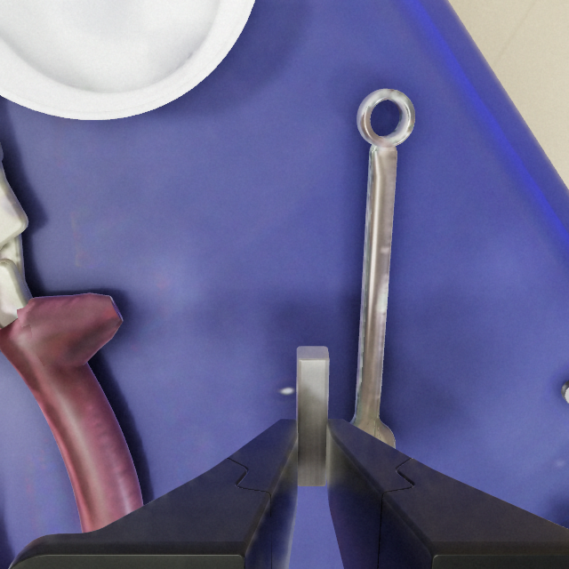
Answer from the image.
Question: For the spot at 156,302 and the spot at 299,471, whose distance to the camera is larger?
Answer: spot at 156,302

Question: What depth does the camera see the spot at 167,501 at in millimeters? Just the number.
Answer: 88

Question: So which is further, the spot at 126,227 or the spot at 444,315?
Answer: spot at 444,315

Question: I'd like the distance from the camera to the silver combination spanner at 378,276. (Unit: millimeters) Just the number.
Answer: 190

